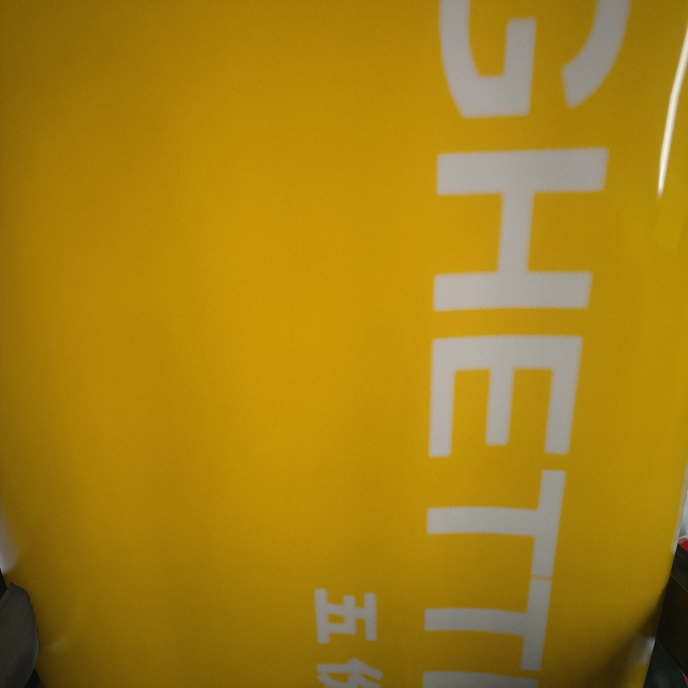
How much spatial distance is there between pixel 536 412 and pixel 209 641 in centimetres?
4.8

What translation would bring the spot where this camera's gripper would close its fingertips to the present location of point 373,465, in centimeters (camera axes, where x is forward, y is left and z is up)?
(-3.2, -0.5, 1.7)

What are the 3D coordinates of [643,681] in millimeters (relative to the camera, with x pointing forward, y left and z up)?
(85, -38, -43)

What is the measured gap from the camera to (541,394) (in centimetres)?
6.5

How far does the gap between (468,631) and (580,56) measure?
2.44 inches

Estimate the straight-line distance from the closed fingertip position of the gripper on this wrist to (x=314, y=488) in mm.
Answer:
34

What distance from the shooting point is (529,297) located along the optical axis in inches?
2.38

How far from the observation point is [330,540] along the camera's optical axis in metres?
0.074

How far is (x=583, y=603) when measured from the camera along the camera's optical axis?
74 millimetres

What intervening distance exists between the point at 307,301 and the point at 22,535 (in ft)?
0.145

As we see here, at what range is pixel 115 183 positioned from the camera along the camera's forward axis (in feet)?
0.191

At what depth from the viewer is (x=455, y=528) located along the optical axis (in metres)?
0.072

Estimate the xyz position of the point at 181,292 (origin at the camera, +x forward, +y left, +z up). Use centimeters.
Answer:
(6.2, 1.5, 0.5)

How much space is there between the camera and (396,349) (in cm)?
6.3

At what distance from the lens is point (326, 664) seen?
0.269ft

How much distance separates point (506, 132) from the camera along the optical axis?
55mm

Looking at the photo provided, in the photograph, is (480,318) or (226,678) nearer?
(480,318)

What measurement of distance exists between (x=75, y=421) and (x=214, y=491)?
0.016 m

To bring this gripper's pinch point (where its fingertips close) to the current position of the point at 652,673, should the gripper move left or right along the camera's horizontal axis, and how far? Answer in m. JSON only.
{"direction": "right", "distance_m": 0.044}

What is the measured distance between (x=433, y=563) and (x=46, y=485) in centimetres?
4.3

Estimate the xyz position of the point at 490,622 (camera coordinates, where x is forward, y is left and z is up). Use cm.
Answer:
(7.7, -1.7, -3.2)

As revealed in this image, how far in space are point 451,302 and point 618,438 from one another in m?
0.022

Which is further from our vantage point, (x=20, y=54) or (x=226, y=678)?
(x=226, y=678)
